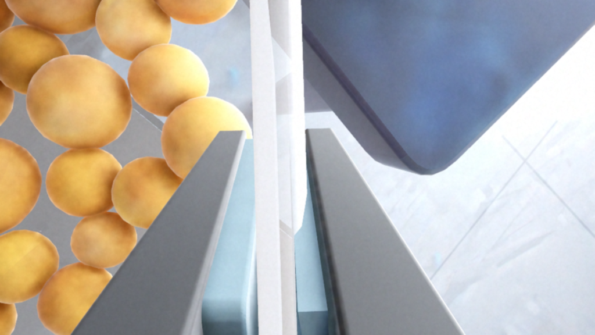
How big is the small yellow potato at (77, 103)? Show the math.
Real size ~ 2.4 cm
Edge pixels: (58, 144), (99, 61)
Apparent size = sqrt((99 - 58)**2 + (144 - 61)**2) = 93 px
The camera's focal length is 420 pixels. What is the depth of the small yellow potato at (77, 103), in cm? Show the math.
Depth = focal length * real size / apparent size = 420 * 2.4 / 93 = 10.8 cm
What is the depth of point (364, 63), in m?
0.258
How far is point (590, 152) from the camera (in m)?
1.192
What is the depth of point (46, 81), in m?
0.104
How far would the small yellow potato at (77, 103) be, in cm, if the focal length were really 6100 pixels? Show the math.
Depth = focal length * real size / apparent size = 6100 * 2.4 / 93 = 157.4 cm
